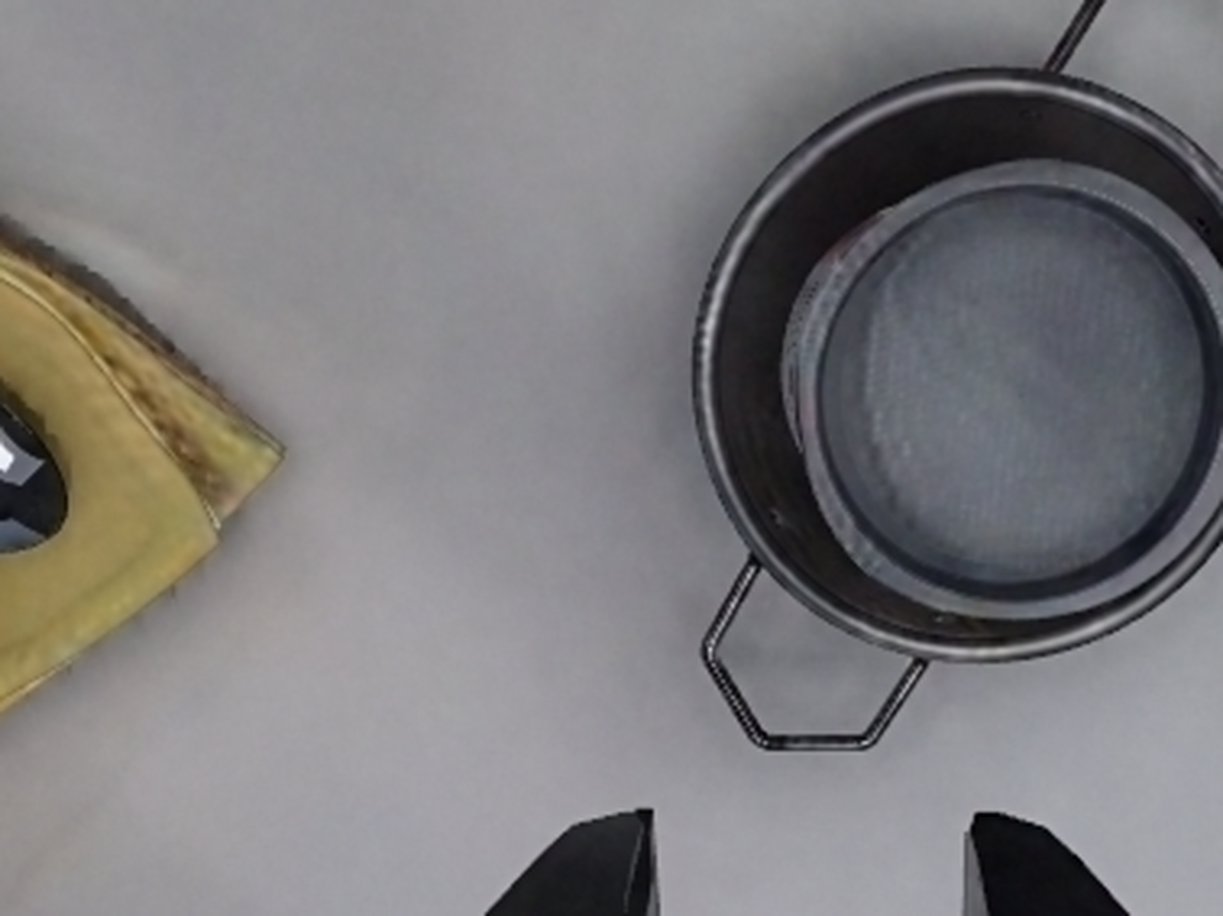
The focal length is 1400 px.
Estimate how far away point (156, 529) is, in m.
0.255
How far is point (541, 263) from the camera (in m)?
0.257
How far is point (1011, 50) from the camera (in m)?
0.250
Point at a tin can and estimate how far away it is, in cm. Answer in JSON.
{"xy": [930, 419], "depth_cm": 20.8}
